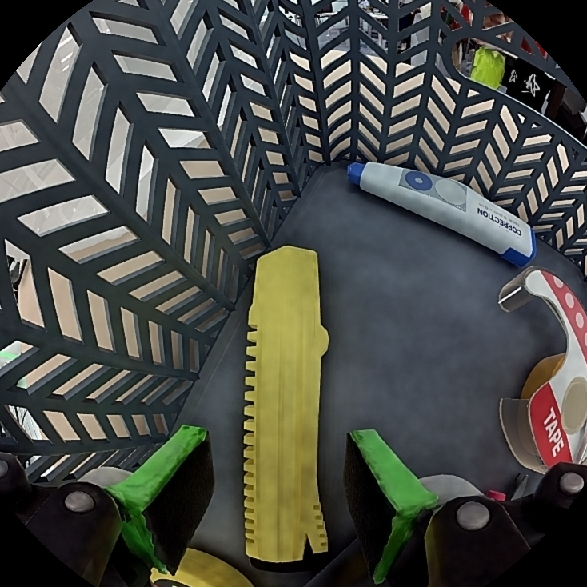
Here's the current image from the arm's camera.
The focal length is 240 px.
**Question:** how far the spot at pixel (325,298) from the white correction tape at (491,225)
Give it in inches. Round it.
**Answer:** It comes to 3 inches.

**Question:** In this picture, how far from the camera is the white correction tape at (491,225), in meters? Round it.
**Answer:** About 0.08 meters from the camera.

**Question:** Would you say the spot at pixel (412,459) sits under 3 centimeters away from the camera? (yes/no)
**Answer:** no

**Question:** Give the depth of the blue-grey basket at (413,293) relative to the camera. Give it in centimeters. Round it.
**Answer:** Approximately 10 centimeters.

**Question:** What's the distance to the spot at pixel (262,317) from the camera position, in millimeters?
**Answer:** It's roughly 84 millimeters from the lens.

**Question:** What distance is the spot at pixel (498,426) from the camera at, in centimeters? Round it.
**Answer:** It's 7 centimeters away.

